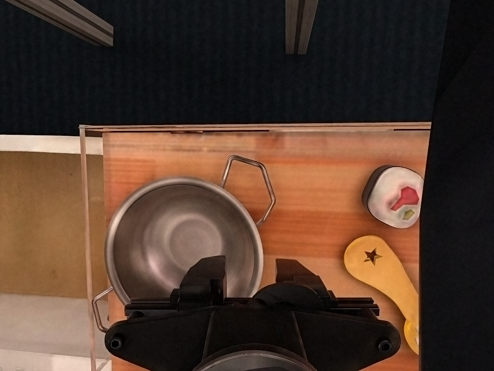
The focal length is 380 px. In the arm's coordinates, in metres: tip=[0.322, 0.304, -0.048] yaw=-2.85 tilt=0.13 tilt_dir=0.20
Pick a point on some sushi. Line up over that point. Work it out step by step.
Sushi: pixel (404, 190)
Going straight down, the gripper lands at: (255, 261)
Gap right in the image ≈ 0.081 m
Gap up in the image ≈ 0.041 m
Image right, in the arm's axes = (cos(yaw), sin(yaw)) = (cos(-2.85), sin(-2.85)) = (-0.958, -0.287)
Image up, in the arm's axes = (-sin(yaw), cos(yaw)) = (0.287, -0.958)
Move = gap right × image right + gap up × image up = 0.081 × (-0.958, -0.287) + 0.041 × (0.287, -0.958) = (-0.066, -0.063) m
New position = tip + move = (0.322, 0.304) + (-0.066, -0.063) = (0.256, 0.241) m
Length of the move = √((-0.066)² + (-0.063)²) = 0.091 m
Already lined up (within 0.02 m)? 0.091 ≥ 0.02, so no
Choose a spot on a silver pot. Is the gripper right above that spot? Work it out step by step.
Silver pot: pixel (159, 250)
Going straight down, the gripper lands at: (255, 261)
Gap right in the image ≈ -0.066 m
Gap up in the image ≈ -0.004 m
Image right, in the arm's axes = (cos(yaw), sin(yaw)) = (cos(-2.85), sin(-2.85)) = (-0.958, -0.287)
Image up, in the arm's axes = (-sin(yaw), cos(yaw)) = (0.287, -0.958)
Move = gap right × image right + gap up × image up = -0.066 × (-0.958, -0.287) + (-0.004) × (0.287, -0.958) = (0.062, 0.023) m
New position = tip + move = (0.322, 0.304) + (0.062, 0.023) = (0.384, 0.327) m
Length of the move = √(0.062² + 0.023²) = 0.066 m
Lined up (within 0.02 m)? 0.066 ≥ 0.02, so no
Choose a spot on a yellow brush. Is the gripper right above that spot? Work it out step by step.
Yellow brush: pixel (388, 268)
Going straight down, the gripper lands at: (255, 261)
Gap right in the image ≈ 0.078 m
Gap up in the image ≈ -0.008 m
Image right, in the arm's axes = (cos(yaw), sin(yaw)) = (cos(-2.85), sin(-2.85)) = (-0.958, -0.287)
Image up, in the arm's axes = (-sin(yaw), cos(yaw)) = (0.287, -0.958)
Move = gap right × image right + gap up × image up = 0.078 × (-0.958, -0.287) + (-0.008) × (0.287, -0.958) = (-0.077, -0.015) m
New position = tip + move = (0.322, 0.304) + (-0.077, -0.015) = (0.245, 0.289) m
Length of the move = √((-0.077)² + (-0.015)²) = 0.078 m
Lined up (within 0.02 m)? 0.078 ≥ 0.02, so no
